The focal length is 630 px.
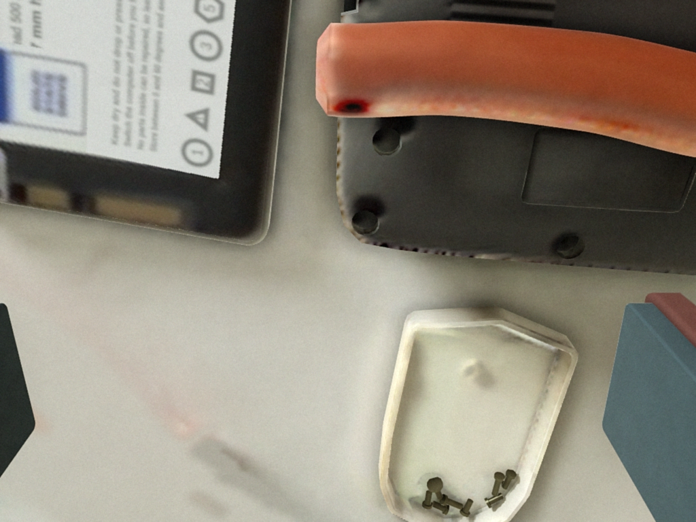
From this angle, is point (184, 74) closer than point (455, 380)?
Yes

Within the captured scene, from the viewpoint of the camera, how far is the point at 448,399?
0.542 ft

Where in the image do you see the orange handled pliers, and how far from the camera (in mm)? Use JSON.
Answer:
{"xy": [494, 77], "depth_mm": 88}

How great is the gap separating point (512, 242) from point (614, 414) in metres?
0.050

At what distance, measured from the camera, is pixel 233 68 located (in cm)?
12.7

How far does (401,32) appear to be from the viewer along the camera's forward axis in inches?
3.49

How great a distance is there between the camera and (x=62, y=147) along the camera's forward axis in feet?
0.436

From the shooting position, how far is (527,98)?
0.089 m

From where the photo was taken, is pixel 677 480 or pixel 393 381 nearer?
pixel 677 480

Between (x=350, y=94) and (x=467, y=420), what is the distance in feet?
0.352

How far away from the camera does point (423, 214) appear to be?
123 millimetres

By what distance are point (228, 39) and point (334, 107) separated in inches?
1.79

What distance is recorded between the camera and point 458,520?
0.587 ft

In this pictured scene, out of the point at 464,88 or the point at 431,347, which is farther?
the point at 431,347

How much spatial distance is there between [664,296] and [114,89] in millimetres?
108

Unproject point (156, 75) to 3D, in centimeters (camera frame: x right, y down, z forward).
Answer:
(-3.9, -3.8, 12.8)

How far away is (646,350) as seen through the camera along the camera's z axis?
0.238 feet

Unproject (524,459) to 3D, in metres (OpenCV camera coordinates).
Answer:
(0.048, 0.054, 0.172)
